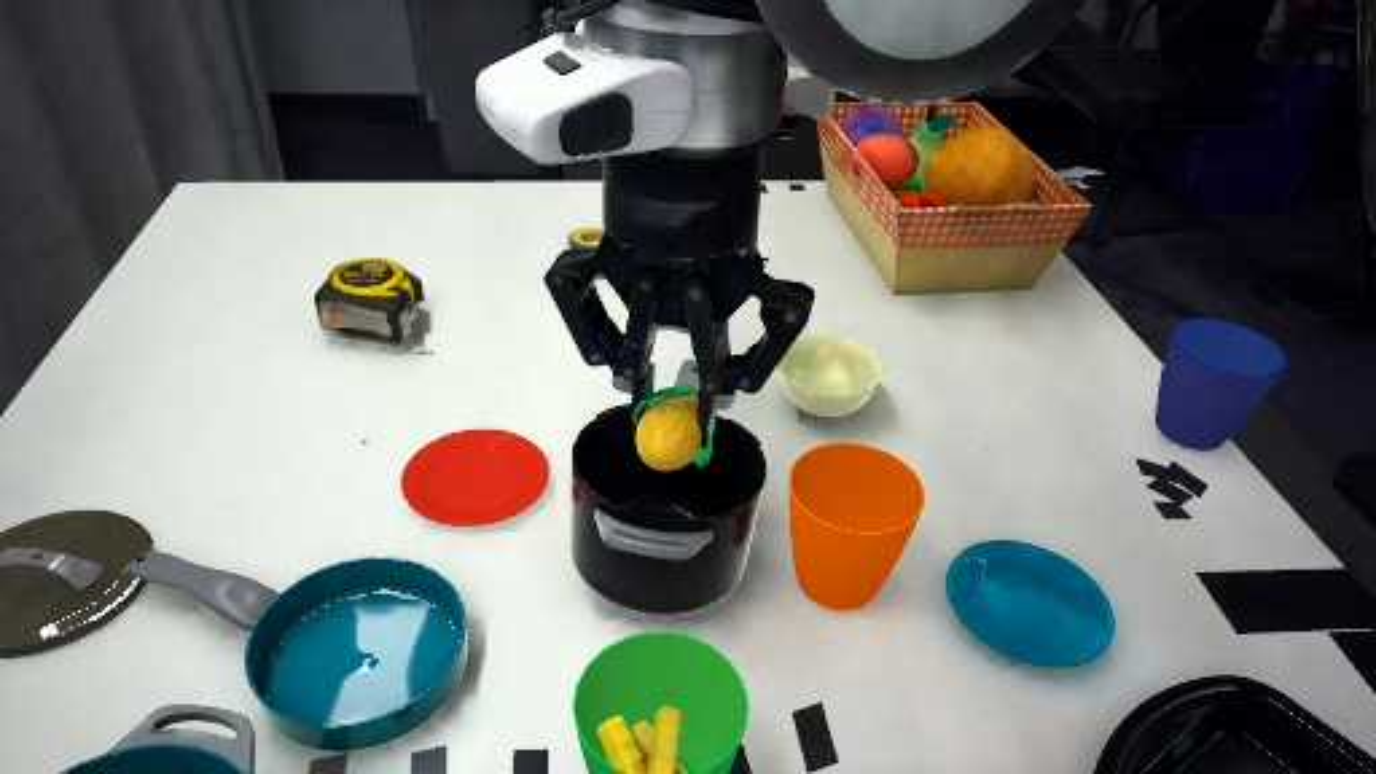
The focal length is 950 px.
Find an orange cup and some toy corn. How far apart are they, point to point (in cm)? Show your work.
Orange cup: at (839, 560), depth ~ 53.3 cm
Toy corn: at (673, 434), depth ~ 49.1 cm
Offset in the image plane ~ 11.8 cm
Depth offset = 53.3 - 49.1 = 4.2 cm
Total distance = sqrt(offset in the image plane**2 + depth offset**2) = sqrt(11.8**2 + 4.2**2) = 12.5 cm
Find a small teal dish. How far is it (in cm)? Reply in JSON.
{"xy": [1065, 616], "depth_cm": 57.4}
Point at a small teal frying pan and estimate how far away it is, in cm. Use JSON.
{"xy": [361, 659], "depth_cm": 52.4}
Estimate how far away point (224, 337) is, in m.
0.775
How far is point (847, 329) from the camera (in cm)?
83.4
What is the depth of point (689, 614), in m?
0.566
